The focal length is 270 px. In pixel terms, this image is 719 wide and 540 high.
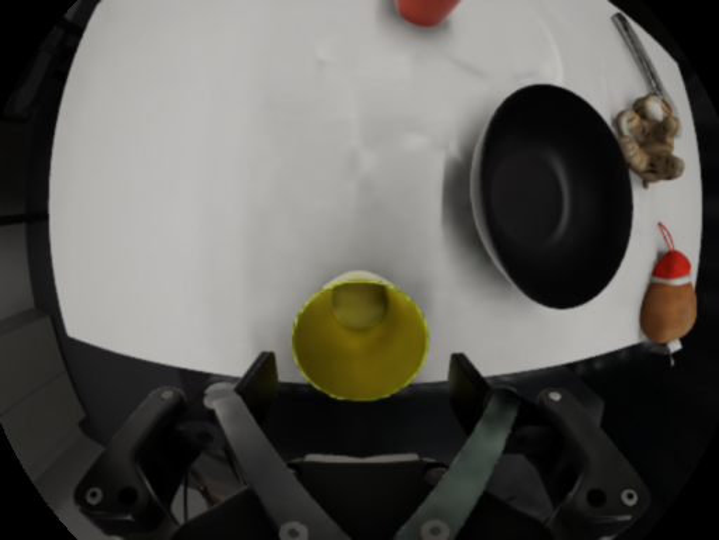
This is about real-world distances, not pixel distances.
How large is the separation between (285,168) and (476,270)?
0.188 metres

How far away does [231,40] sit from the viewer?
0.179m

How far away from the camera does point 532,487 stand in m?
0.239

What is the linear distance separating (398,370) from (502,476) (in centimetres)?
24.3

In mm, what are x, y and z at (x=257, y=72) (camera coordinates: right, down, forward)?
(-94, -182, 189)

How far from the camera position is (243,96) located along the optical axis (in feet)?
0.633

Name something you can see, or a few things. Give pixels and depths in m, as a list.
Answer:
- black bowl (546, 224): 0.213 m
- yellow cup (379, 336): 0.208 m

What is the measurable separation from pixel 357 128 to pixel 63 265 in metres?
0.441

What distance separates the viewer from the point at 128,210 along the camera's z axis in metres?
0.209

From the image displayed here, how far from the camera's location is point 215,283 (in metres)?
0.225

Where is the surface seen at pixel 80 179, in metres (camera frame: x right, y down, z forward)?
(-0.361, -0.117, 0.198)

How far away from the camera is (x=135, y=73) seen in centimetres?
17.7

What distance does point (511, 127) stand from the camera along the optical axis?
0.181 meters

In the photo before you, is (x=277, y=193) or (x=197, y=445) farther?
(x=277, y=193)

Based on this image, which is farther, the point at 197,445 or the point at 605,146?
the point at 605,146

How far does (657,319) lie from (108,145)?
29.07 inches

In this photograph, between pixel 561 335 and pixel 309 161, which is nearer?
pixel 309 161

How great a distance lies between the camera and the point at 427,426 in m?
0.248
